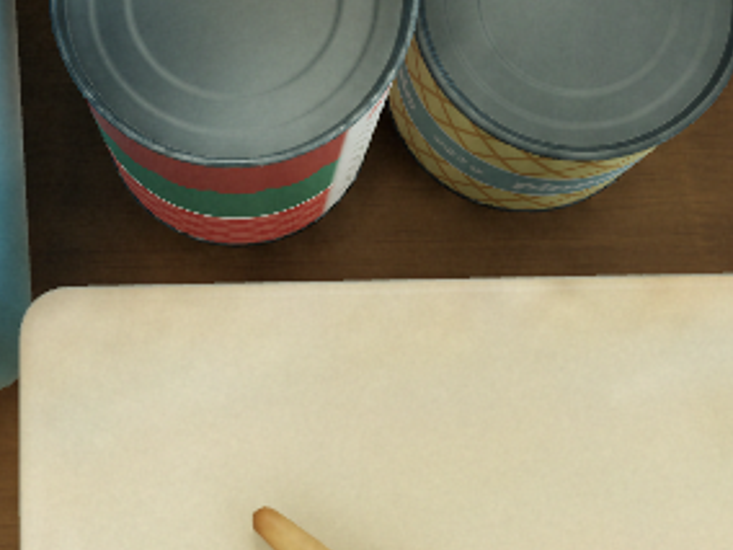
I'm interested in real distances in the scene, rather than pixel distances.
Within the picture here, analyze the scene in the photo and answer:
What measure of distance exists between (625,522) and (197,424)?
0.062m

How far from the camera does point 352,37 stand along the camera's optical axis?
0.681 feet

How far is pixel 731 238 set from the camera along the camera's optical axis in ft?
0.948

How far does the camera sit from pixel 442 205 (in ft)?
0.932

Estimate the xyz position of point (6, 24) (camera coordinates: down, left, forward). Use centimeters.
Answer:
(-4.8, 6.8, 22.3)

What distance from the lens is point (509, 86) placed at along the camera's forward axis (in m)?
0.235

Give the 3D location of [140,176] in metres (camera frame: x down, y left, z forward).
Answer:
(-0.019, 0.045, 0.235)

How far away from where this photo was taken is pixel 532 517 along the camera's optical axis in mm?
175

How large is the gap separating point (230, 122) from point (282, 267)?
79 millimetres

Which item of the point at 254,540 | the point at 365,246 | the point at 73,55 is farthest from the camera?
the point at 365,246

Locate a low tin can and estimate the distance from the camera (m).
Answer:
[566, 60], 0.237 m

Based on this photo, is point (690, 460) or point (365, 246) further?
point (365, 246)

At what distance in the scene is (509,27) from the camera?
0.237 meters

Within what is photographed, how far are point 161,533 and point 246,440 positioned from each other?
1.8 centimetres

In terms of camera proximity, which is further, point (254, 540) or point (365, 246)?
point (365, 246)

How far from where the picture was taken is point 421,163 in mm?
283

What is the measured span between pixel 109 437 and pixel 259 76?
7.0cm

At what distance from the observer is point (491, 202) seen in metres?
0.280
